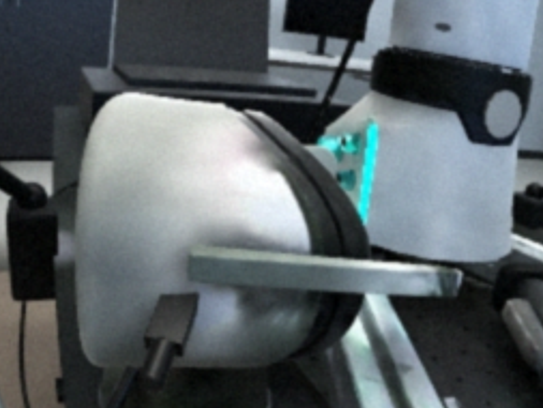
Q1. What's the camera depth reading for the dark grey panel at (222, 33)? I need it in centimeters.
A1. 110.8 centimeters

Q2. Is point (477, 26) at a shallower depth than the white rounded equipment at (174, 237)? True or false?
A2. false

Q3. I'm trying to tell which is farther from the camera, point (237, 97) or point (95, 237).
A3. point (237, 97)

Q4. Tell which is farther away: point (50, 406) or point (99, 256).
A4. point (50, 406)

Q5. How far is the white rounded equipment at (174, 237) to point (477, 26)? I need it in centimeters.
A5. 27.4 centimeters

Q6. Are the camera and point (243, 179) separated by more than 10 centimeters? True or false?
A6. true

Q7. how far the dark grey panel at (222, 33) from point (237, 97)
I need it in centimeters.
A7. 33.4 centimeters

